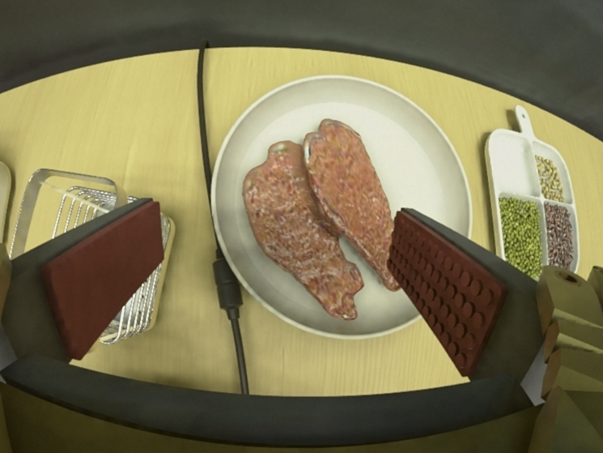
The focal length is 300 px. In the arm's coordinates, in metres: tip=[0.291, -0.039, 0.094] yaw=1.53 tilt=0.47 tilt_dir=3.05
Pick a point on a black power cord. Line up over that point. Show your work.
Black power cord: pixel (229, 295)
Where the gripper would land: (271, 252)
Gap right in the image ≈ -0.028 m
Gap up in the image ≈ -0.032 m
Image right, in the arm's axes = (cos(yaw), sin(yaw)) = (cos(1.53), sin(1.53)) = (0.041, 0.999)
Image up, in the arm's axes = (-sin(yaw), cos(yaw)) = (-0.999, 0.041)
Move = gap right × image right + gap up × image up = -0.028 × (0.041, 0.999) + (-0.032) × (-0.999, 0.041) = (0.031, -0.029) m
Target = tip + move = (0.291, -0.039) + (0.031, -0.029) = (0.322, -0.068) m
Length of the move = √(0.031² + (-0.029)²) = 0.042 m
Lined up before moving (within 0.02 m)? 0.042 ≥ 0.02, so no
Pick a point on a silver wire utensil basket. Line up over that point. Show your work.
Silver wire utensil basket: pixel (121, 195)
Where the gripper would land: (271, 252)
Gap right in the image ≈ -0.077 m
Gap up in the image ≈ 0.018 m
Image right, in the arm's axes = (cos(yaw), sin(yaw)) = (cos(1.53), sin(1.53)) = (0.041, 0.999)
Image up, in the arm's axes = (-sin(yaw), cos(yaw)) = (-0.999, 0.041)
Move = gap right × image right + gap up × image up = -0.077 × (0.041, 0.999) + 0.018 × (-0.999, 0.041) = (-0.021, -0.076) m
Target = tip + move = (0.291, -0.039) + (-0.021, -0.076) = (0.270, -0.115) m
Length of the move = √((-0.021)² + (-0.076)²) = 0.079 m
Lined up before moving (within 0.02 m)? 0.079 ≥ 0.02, so no
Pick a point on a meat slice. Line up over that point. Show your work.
Meat slice: pixel (355, 208)
Where the gripper would land: (271, 252)
Gap right in the image ≈ 0.062 m
Gap up in the image ≈ 0.034 m
Image right, in the arm's axes = (cos(yaw), sin(yaw)) = (cos(1.53), sin(1.53)) = (0.041, 0.999)
Image up, in the arm's axes = (-sin(yaw), cos(yaw)) = (-0.999, 0.041)
Move = gap right × image right + gap up × image up = 0.062 × (0.041, 0.999) + 0.034 × (-0.999, 0.041) = (-0.031, 0.063) m
Target = tip + move = (0.291, -0.039) + (-0.031, 0.063) = (0.260, 0.024) m
Length of the move = √((-0.031)² + 0.063²) = 0.070 m
Lined up before moving (within 0.02 m)? 0.070 ≥ 0.02, so no
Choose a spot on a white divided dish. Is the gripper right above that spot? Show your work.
White divided dish: pixel (521, 167)
Where the gripper would land: (271, 252)
Gap right in the image ≈ 0.282 m
Gap up in the image ≈ 0.106 m
Image right, in the arm's axes = (cos(yaw), sin(yaw)) = (cos(1.53), sin(1.53)) = (0.041, 0.999)
Image up, in the arm's axes = (-sin(yaw), cos(yaw)) = (-0.999, 0.041)
Move = gap right × image right + gap up × image up = 0.282 × (0.041, 0.999) + 0.106 × (-0.999, 0.041) = (-0.094, 0.286) m
Target = tip + move = (0.291, -0.039) + (-0.094, 0.286) = (0.197, 0.247) m
Length of the move = √((-0.094)² + 0.286²) = 0.301 m
Lined up (within 0.02 m)? 0.301 ≥ 0.02, so no
